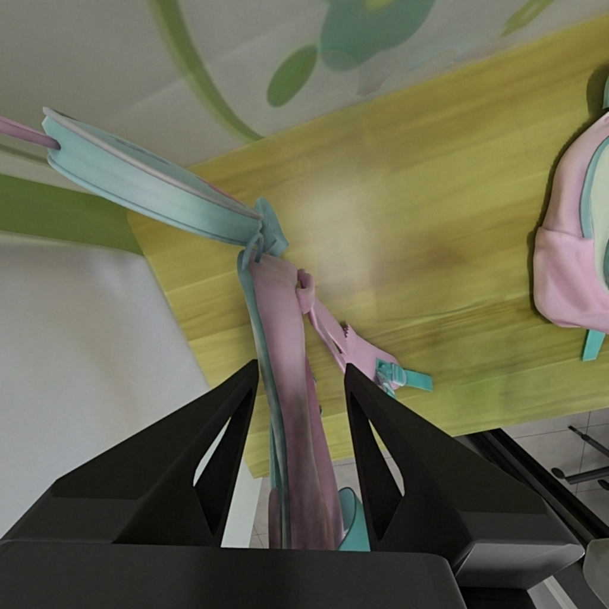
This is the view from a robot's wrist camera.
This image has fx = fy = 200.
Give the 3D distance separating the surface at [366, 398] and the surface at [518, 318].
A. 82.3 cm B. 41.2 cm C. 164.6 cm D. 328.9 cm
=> B. 41.2 cm
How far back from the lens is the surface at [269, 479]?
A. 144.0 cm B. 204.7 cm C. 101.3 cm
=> A. 144.0 cm
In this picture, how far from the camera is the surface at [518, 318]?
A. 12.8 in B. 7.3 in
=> A. 12.8 in
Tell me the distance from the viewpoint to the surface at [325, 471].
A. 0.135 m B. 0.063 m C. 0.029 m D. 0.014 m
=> A. 0.135 m
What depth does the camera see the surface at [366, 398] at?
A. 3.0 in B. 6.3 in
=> A. 3.0 in
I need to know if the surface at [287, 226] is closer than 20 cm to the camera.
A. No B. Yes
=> A. No
